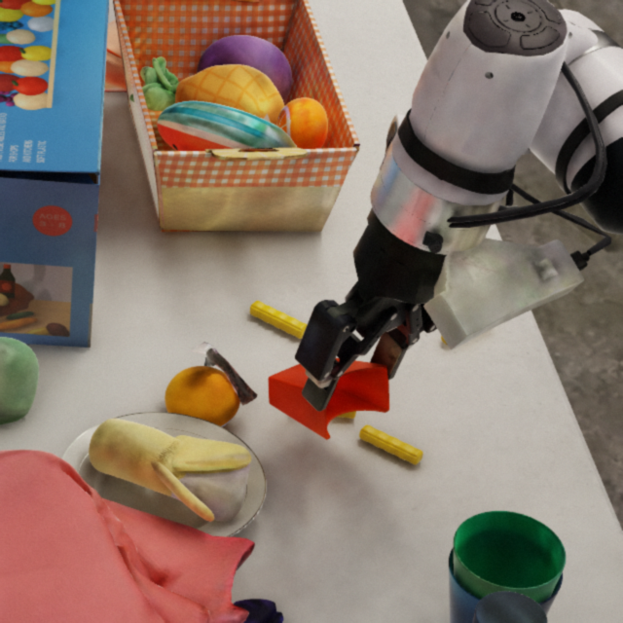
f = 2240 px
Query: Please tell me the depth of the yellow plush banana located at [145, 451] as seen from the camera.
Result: 1.64 meters
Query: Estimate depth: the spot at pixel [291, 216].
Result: 1.97 meters
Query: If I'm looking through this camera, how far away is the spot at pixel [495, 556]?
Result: 1.58 meters
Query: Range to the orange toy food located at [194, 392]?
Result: 1.73 meters
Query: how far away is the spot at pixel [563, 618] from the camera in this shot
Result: 1.63 meters
